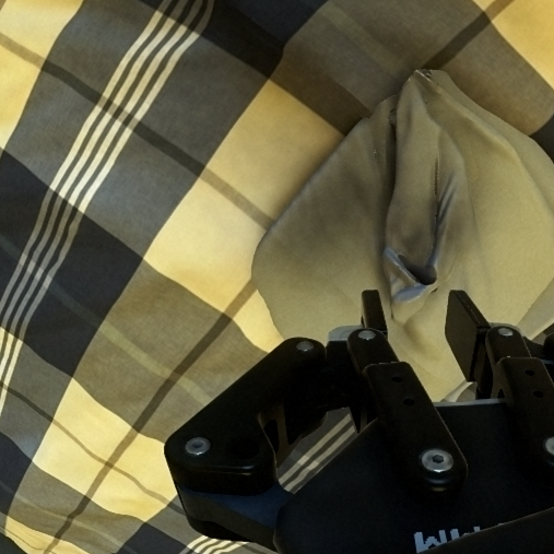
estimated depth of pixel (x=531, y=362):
90 millimetres
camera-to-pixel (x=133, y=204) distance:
295 millimetres
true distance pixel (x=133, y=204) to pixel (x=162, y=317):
91 millimetres
